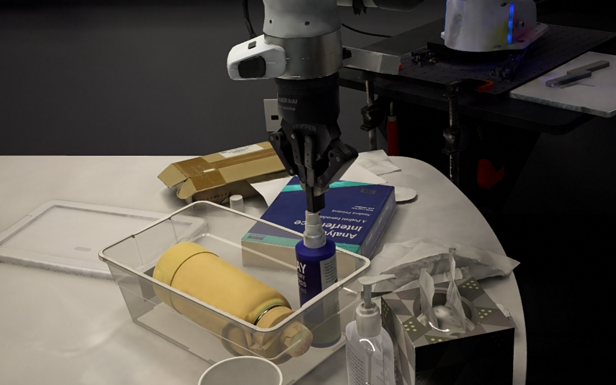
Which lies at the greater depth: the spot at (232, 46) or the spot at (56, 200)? the spot at (232, 46)
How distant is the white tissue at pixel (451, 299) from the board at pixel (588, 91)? about 2 ft
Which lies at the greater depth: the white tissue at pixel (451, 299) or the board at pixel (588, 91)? the board
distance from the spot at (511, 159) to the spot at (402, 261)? about 4 ft
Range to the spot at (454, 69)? about 5 ft
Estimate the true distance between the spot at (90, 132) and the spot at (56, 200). about 4 ft
